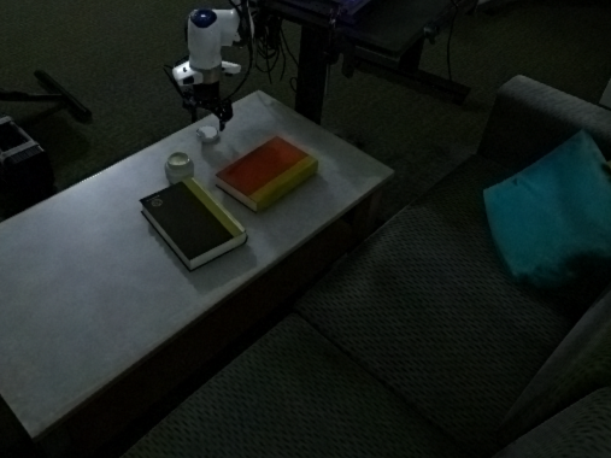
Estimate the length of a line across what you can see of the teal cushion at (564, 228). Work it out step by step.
Actual size ≈ 29.2 cm
Opposite edges: (527, 167), (592, 275)
Apparent size = √((592 − 527)² + (275 − 167)²) = 126 px
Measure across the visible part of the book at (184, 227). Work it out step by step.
Actual size ≈ 16.7 cm
Opposite edges: (166, 242), (218, 200)
Apparent size = √((218 − 166)² + (242 − 200)²) = 67 px
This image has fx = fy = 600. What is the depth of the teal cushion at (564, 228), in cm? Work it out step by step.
Depth = focal length × actual size / apparent size = 600 × 29.2 / 126 = 139.0 cm
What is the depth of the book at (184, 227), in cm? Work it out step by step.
Depth = focal length × actual size / apparent size = 600 × 16.7 / 67 = 149.6 cm
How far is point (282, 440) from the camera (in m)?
1.185
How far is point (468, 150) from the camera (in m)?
2.497
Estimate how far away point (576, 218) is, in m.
1.332
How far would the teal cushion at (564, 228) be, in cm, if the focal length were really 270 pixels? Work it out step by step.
Depth = focal length × actual size / apparent size = 270 × 29.2 / 126 = 62.6 cm
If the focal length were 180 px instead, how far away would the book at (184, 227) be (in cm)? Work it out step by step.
Depth = focal length × actual size / apparent size = 180 × 16.7 / 67 = 44.9 cm
